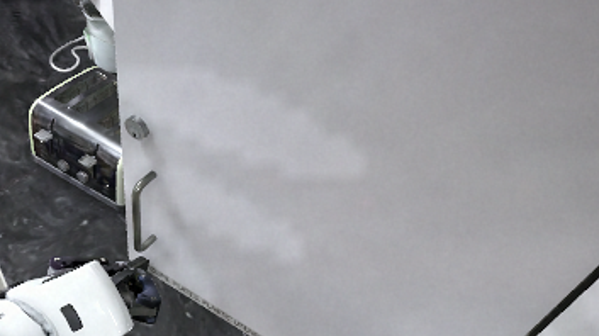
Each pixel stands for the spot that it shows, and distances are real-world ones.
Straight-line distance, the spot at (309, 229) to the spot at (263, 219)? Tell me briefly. Just about 4.7cm.
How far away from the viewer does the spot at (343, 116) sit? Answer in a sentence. I'd estimate 37.1cm.
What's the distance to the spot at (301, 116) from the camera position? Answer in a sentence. The spot at (301, 116) sits about 39.1cm away.
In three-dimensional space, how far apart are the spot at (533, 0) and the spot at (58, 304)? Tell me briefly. Looks like 38.2cm.
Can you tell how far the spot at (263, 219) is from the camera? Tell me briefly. 48.0cm or so.
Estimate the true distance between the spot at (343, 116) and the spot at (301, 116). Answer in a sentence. It comes to 3.5cm.
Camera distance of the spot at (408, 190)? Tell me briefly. Close to 37.9cm.
